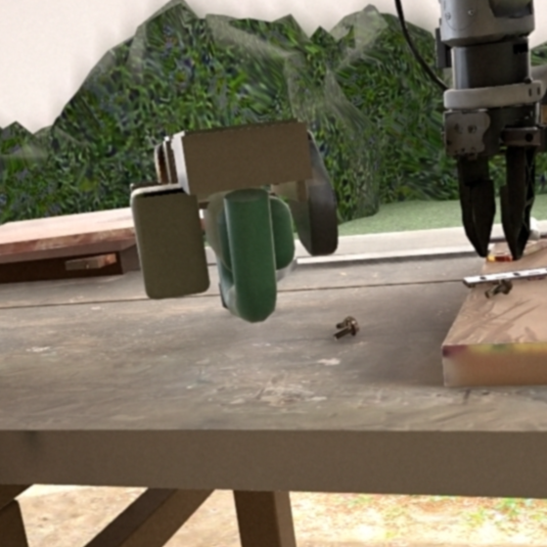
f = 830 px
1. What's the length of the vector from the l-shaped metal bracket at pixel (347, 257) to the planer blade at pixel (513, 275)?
About 34.9 centimetres, straight-line.
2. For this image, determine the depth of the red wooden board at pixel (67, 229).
I'd estimate 109.7 centimetres.
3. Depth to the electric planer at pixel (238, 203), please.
Roughly 53.9 centimetres.
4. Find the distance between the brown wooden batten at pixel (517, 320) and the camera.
About 49.6 centimetres.
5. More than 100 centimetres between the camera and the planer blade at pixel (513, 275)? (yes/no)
No
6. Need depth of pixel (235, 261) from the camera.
Estimated at 56.0 centimetres.
